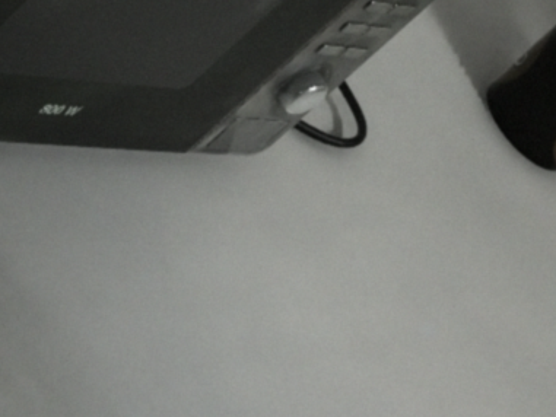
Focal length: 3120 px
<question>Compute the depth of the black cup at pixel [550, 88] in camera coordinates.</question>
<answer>About 2.36 meters from the camera.</answer>
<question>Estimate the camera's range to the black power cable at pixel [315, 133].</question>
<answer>Somewhere near 2.15 meters.</answer>
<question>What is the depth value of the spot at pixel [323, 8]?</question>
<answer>Its depth is about 1.90 meters.</answer>
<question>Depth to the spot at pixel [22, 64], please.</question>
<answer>The spot at pixel [22, 64] sits about 1.76 meters away.</answer>
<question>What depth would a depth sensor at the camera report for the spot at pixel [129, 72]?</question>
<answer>The depth is 1.84 meters.</answer>
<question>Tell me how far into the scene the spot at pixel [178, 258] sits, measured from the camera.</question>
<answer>Looks like 1.93 meters.</answer>
